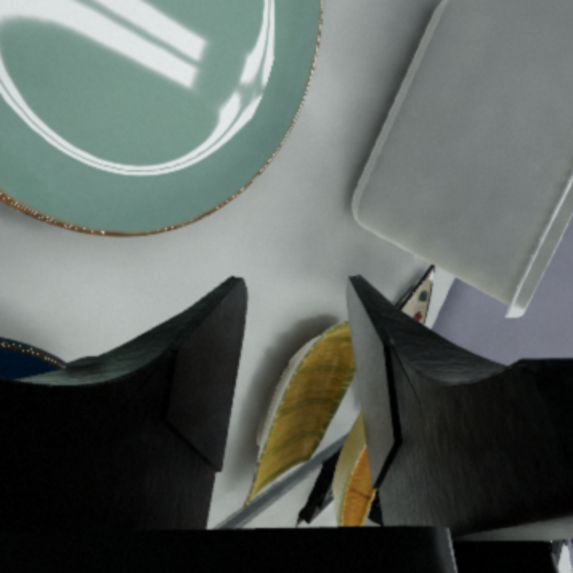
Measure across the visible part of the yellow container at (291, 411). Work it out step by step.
Real size ≈ 21.3 cm
Edge pixels: (258, 492), (343, 321)
Size in the image = √((343 − 258)² + (492 − 321)²) = 191 px
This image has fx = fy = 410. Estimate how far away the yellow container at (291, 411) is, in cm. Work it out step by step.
Depth = focal length × real size ÷ size in the image = 410 × 21.3 ÷ 191 = 45.7 cm
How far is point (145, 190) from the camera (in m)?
0.202
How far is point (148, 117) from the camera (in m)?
0.194
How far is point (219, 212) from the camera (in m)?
0.267
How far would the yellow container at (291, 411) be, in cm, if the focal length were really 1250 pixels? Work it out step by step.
Depth = focal length × real size ÷ size in the image = 1250 × 21.3 ÷ 191 = 139.4 cm
